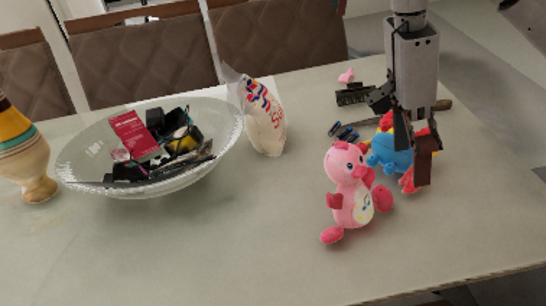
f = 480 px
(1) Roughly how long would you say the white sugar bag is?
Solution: 228 mm
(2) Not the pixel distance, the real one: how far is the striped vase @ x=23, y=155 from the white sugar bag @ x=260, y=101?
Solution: 475 mm
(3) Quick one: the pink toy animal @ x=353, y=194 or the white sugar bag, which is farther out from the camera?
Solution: the white sugar bag
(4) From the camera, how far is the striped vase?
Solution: 942 mm
